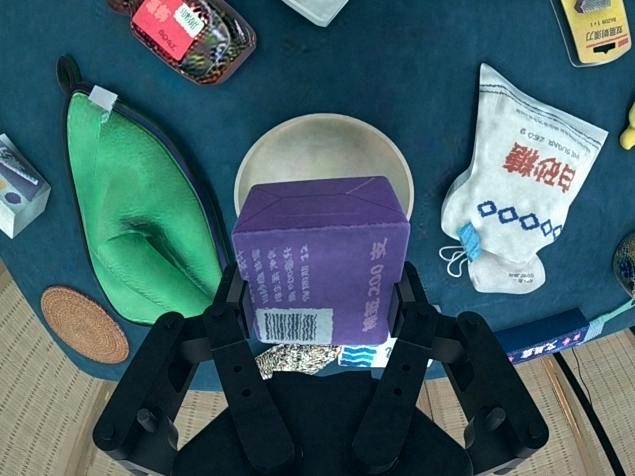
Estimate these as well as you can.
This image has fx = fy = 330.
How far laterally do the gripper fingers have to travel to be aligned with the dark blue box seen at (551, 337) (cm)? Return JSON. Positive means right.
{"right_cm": 30.2}
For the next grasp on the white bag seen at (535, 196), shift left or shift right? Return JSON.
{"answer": "right"}
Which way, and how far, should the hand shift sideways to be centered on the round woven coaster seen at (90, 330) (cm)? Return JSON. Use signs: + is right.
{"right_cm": -32.4}
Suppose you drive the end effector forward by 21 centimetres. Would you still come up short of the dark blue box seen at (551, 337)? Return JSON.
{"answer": false}
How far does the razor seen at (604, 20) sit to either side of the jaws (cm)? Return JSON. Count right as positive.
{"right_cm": 25.0}
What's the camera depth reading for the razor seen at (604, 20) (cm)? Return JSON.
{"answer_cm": 16.2}
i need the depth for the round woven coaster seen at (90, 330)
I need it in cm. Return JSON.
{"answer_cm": 37.6}
